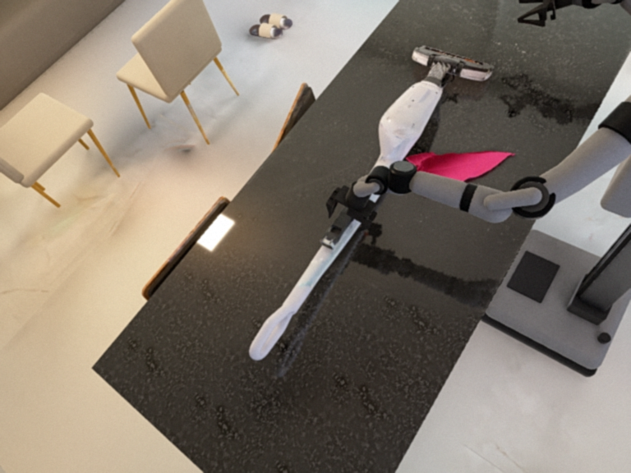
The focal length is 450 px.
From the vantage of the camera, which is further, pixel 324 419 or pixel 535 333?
pixel 535 333

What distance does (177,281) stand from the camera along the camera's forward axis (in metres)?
1.362

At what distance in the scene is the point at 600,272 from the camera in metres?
1.570

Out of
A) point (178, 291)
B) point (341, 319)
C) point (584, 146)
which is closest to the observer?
point (584, 146)

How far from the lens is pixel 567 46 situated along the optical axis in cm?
150.9

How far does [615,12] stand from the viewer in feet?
5.048

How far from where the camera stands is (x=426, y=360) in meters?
1.116

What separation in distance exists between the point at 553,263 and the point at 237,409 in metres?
1.500

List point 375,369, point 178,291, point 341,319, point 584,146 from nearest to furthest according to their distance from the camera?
point 584,146, point 375,369, point 341,319, point 178,291

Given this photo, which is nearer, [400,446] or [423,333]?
[400,446]

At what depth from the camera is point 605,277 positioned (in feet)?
5.131

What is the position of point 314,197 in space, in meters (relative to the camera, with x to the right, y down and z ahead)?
(-0.004, -0.123, 1.413)

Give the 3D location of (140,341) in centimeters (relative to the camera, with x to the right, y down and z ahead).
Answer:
(-50.1, 30.1, 129.0)

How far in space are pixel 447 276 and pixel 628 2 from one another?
91.1 cm

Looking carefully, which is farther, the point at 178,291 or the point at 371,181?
the point at 178,291

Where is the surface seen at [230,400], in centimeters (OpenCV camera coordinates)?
(-22.0, 42.4, 116.1)

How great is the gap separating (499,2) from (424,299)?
120.7 cm

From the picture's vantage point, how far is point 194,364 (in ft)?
4.025

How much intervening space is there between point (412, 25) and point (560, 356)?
57.24 inches

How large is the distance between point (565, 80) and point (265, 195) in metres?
1.032

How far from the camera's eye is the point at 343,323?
1202 mm

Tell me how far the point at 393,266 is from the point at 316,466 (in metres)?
0.540

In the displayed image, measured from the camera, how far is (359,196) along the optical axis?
44.42 inches
